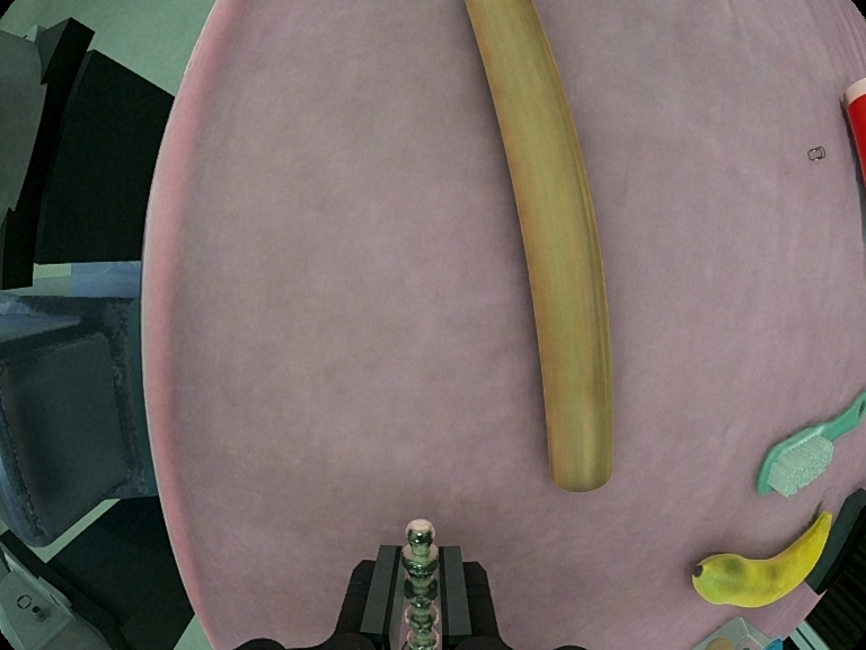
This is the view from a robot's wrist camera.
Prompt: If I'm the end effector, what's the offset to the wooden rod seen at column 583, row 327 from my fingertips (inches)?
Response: 2.0in to the right, 2.9in up and 0.9in forward

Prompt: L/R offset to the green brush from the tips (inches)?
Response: 8.6in to the right

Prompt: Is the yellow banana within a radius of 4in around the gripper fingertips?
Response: No

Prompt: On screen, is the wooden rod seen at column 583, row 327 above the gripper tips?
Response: Yes

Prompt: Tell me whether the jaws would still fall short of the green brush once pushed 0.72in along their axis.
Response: Yes

